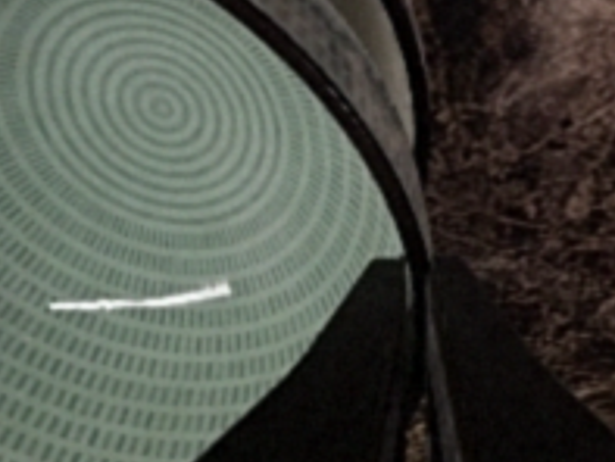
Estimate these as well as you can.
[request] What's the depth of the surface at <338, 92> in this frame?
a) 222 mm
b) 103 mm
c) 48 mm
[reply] b
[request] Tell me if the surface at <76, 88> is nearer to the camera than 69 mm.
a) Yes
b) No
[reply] b
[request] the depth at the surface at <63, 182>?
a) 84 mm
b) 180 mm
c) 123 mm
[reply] b
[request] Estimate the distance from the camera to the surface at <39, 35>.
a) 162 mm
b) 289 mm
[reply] a
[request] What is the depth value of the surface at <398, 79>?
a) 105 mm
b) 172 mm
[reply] b
